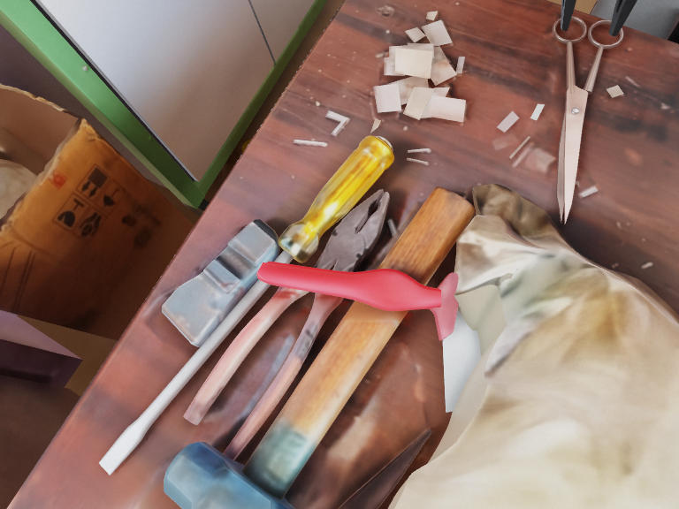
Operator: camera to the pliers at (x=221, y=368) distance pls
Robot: ~37.1 centimeters
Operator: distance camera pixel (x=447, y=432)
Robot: ~32.7 centimeters
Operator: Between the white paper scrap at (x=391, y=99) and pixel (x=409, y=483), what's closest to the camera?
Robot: Pixel (x=409, y=483)
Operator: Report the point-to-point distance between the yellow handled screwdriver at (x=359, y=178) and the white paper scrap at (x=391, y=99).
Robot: ~8.2 centimeters
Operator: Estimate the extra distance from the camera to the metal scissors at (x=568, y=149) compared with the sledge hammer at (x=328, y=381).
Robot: ~5.6 centimeters
